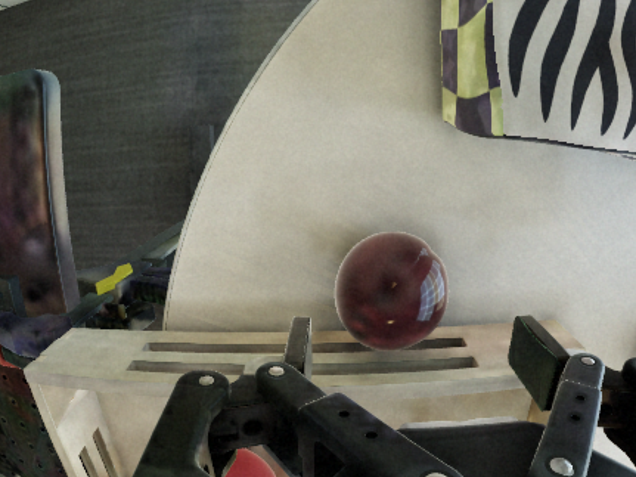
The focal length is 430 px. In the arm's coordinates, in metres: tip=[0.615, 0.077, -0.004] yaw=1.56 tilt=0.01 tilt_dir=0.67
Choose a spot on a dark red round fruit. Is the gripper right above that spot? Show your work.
Dark red round fruit: pixel (381, 268)
Where the gripper would land: (409, 322)
Offset right in the picture ≈ -0.011 m
Offset up in the picture ≈ 0.021 m
Picture right, in the arm's axes = (cos(yaw), sin(yaw)) = (cos(1.56), sin(1.56)) = (0.011, 1.000)
Picture up, in the arm's axes = (-sin(yaw), cos(yaw)) = (-1.000, 0.011)
Move = offset right · picture right + offset up · picture up = -0.011 · (0.011, 1.000) + 0.021 · (-1.000, 0.011) = (-0.021, -0.011) m
New position = tip + move = (0.615, 0.077) + (-0.021, -0.011) = (0.594, 0.066) m
Distance to move = √((-0.021)² + (-0.011)²) = 0.024 m
Lined up (within 0.02 m)? 0.024 ≥ 0.02, so no
